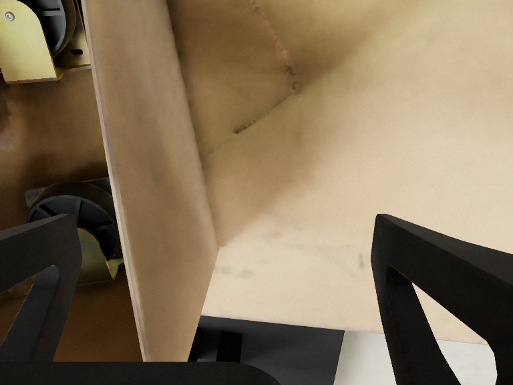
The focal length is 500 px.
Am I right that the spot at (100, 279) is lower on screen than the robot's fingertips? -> Yes.
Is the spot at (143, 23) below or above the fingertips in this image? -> In the image, the spot at (143, 23) is above the fingertips.
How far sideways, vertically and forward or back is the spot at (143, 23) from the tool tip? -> Move the gripper 3.8 centimeters left, 3.6 centimeters up and 10.2 centimeters forward.
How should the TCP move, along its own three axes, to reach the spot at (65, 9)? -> About 8.2 centimeters left, 3.6 centimeters up and 14.0 centimeters forward.
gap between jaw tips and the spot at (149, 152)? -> About 7.3 centimeters straight-line.
